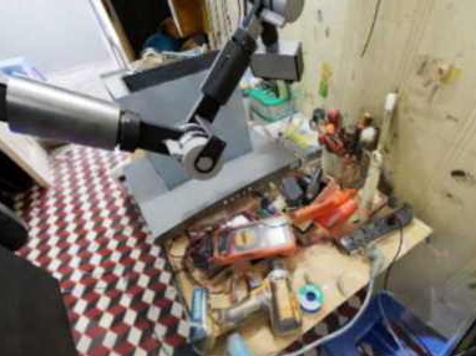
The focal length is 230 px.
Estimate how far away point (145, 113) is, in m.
0.584
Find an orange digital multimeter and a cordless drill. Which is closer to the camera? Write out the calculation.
Orange digital multimeter: at (248, 245), depth ≈ 54.1 cm
Cordless drill: at (203, 320), depth ≈ 44.9 cm
Compare the depths: 44.9 < 54.1
Closer to the camera: cordless drill
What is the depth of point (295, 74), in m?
0.625
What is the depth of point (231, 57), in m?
0.469
